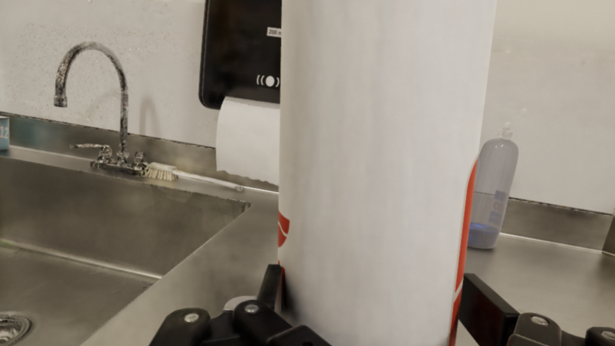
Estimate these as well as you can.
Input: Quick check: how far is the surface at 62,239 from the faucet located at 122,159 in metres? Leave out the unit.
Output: 0.271
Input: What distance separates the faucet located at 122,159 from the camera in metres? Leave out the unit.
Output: 0.860
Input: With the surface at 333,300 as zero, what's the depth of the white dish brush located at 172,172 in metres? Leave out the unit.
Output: 0.733
